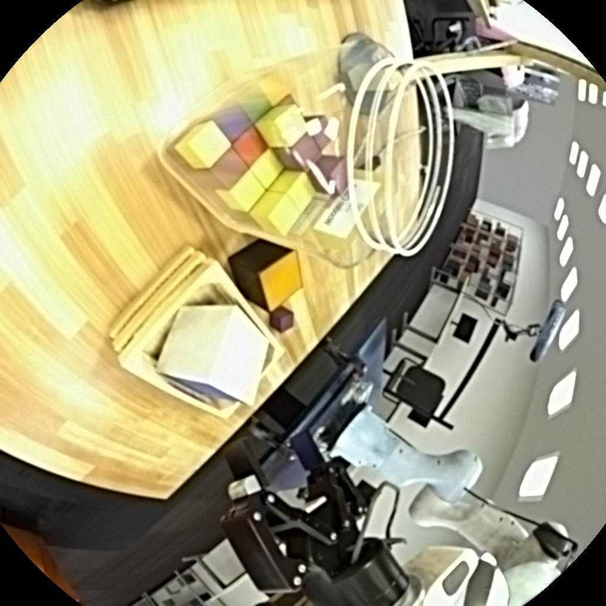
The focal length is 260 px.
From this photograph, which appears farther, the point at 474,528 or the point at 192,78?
the point at 474,528

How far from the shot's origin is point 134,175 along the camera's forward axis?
15.8 centimetres

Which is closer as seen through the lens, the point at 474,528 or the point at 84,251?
the point at 84,251

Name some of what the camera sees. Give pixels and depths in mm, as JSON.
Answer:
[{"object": "clear plastic container", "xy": [282, 131], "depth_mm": 82}, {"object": "purple cube", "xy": [280, 315], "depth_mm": 345}, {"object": "white cube", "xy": [226, 339], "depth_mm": 201}, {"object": "desk lamp", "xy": [463, 59], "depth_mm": 174}]

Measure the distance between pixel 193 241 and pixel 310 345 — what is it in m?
0.314

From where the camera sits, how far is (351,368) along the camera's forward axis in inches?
25.02

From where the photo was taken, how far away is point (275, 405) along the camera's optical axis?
60.9cm

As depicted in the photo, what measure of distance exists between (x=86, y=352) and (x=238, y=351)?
0.150m

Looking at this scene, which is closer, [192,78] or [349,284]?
[192,78]

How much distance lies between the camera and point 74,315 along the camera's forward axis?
15.9 cm

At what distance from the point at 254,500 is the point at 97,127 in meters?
0.276

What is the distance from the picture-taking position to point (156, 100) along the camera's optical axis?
5.43 inches

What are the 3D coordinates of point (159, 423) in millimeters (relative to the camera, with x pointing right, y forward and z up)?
(-185, 272, -155)

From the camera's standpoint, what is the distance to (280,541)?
0.127 metres

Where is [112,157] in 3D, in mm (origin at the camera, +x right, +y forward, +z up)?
(-145, 137, 111)

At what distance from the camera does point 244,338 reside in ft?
0.742

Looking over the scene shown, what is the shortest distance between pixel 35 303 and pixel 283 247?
0.243 m

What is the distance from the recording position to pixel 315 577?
0.098 m
